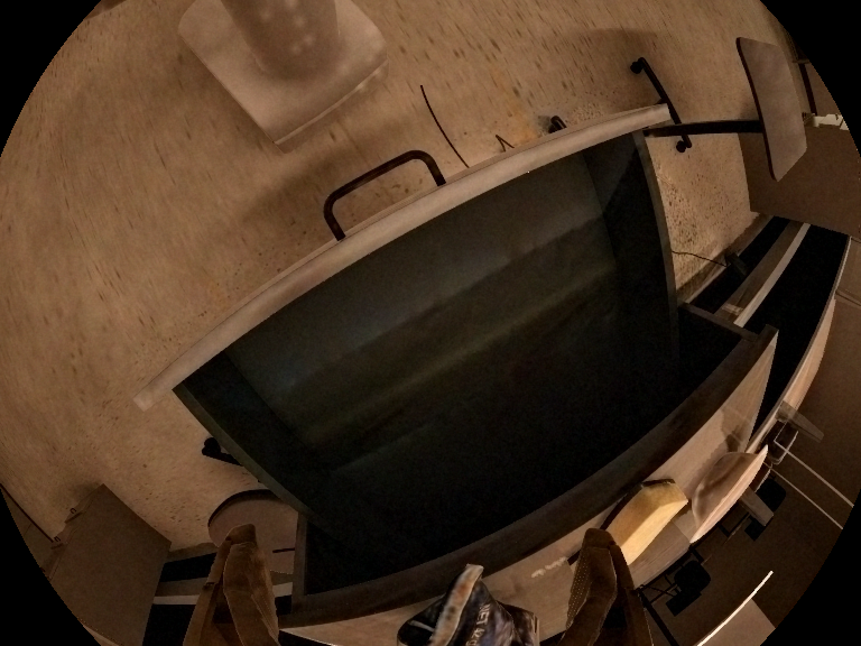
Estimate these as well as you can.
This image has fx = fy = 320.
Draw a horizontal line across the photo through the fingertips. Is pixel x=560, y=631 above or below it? Below
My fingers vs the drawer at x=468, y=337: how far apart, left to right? Right: 49 millimeters
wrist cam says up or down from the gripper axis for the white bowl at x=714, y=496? Down
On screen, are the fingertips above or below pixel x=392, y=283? Below
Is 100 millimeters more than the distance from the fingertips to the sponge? No
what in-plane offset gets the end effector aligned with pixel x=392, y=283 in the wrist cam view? Left: 35 millimeters / up: 128 millimeters
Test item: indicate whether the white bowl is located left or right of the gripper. Right
